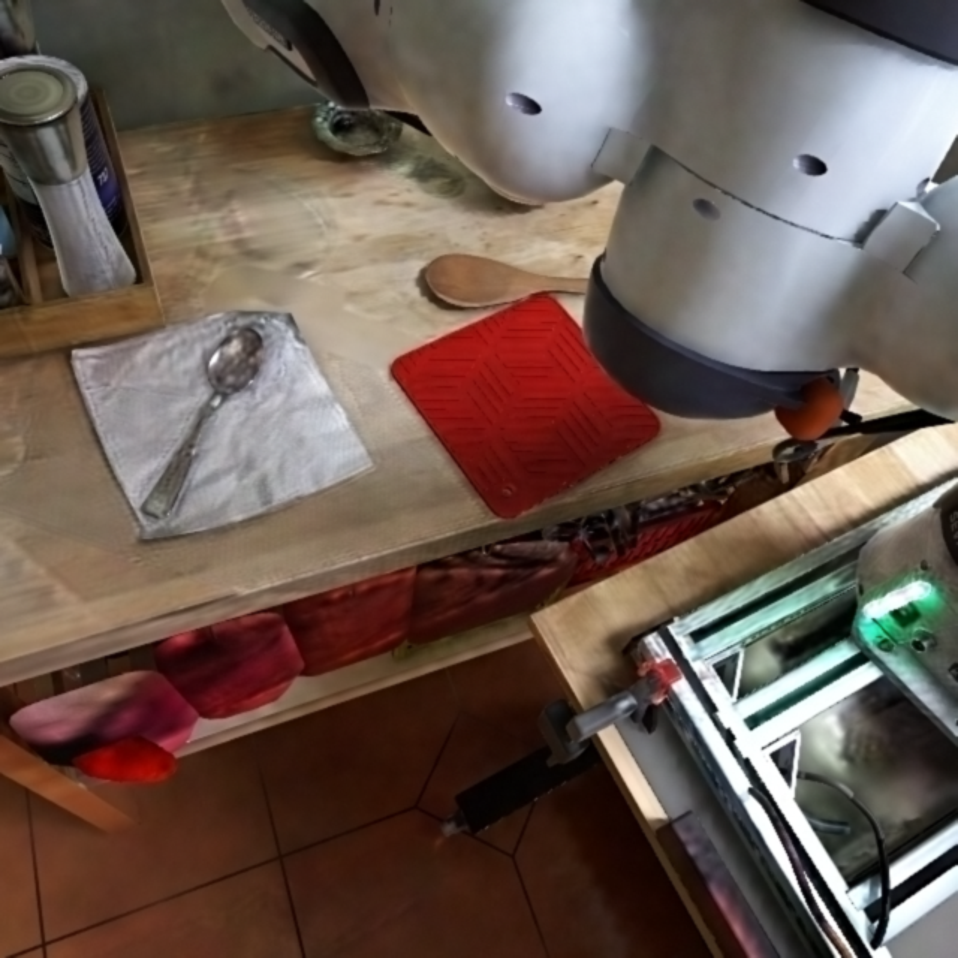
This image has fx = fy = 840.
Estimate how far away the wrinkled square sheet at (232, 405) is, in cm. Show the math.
Actual span ~ 18.6 cm
Edges: (106, 456), (320, 371)
Span in the image = sqrt((320 - 106)**2 + (456 - 371)**2) = 230 px
Depth = focal length * actual span / span in the image = 840 * 18.6 / 230 = 67.9 cm
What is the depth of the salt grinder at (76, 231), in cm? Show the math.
Actual span ~ 4.7 cm
Edges: (52, 240), (109, 221)
Span in the image = sqrt((109 - 52)**2 + (240 - 221)**2) = 60 px
Depth = focal length * actual span / span in the image = 840 * 4.7 / 60 = 65.8 cm
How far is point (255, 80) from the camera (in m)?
0.877
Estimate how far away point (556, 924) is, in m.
1.372
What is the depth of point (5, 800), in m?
1.361
